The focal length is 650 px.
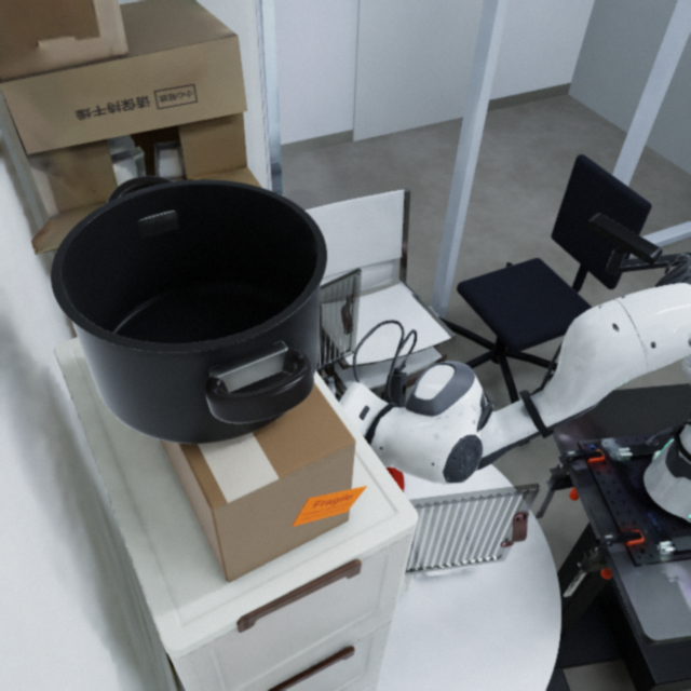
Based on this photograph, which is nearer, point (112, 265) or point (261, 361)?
point (261, 361)

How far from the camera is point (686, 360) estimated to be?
0.926 m

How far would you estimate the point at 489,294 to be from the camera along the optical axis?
2656mm

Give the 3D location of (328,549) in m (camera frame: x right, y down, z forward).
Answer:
(-0.018, 0.221, 0.702)

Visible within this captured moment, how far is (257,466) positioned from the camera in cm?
59.2

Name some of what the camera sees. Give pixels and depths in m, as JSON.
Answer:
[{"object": "office chair", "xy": [515, 295], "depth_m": 2.657}, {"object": "black cooking pot", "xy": [136, 289], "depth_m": 0.707}]

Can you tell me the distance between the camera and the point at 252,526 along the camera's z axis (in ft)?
2.025

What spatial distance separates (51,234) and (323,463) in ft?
3.773

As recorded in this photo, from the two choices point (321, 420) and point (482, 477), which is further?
point (482, 477)

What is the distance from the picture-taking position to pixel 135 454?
2.552ft

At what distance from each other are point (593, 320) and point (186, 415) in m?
0.569

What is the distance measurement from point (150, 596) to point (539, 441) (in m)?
2.302

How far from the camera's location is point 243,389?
22.02 inches

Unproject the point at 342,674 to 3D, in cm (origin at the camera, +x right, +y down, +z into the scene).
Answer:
(-0.4, 50.8, 99.9)

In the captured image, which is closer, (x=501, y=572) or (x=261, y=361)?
(x=261, y=361)

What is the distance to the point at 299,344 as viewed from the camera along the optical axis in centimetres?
58.2

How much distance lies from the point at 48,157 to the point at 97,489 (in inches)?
30.32

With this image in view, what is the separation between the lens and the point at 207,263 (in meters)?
0.732
